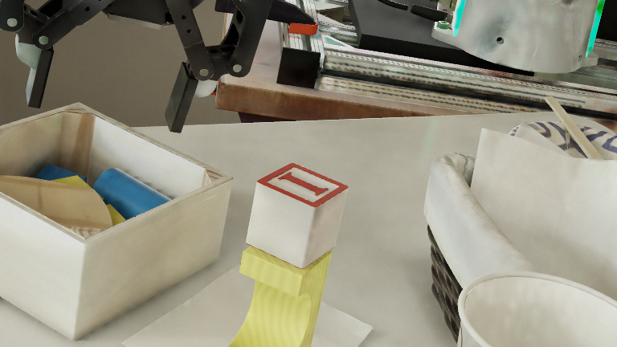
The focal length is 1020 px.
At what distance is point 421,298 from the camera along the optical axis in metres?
0.666

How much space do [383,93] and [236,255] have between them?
0.421 metres

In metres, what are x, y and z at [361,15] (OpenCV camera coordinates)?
(0.060, -0.176, 1.134)

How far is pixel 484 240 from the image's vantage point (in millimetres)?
574

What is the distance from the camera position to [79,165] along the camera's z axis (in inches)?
27.28

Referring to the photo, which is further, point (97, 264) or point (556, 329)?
point (97, 264)

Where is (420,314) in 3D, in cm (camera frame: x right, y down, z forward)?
(7.1, 9.0, 64.8)

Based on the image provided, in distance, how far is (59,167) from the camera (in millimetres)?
691

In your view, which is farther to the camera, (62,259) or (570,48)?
(570,48)

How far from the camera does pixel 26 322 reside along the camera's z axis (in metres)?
0.565

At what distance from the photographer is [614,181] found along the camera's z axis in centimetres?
66.0

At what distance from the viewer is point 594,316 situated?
474mm

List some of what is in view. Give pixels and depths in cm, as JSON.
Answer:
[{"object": "yellow block", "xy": [282, 304], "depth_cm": 45.7}, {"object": "cream spoon", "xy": [593, 153], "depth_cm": 88.8}]

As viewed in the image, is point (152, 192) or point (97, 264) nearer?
point (97, 264)

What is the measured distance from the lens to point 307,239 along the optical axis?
1.387 ft

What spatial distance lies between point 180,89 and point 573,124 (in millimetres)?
445

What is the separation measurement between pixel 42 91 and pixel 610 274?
14.11 inches

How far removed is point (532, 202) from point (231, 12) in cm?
49.3
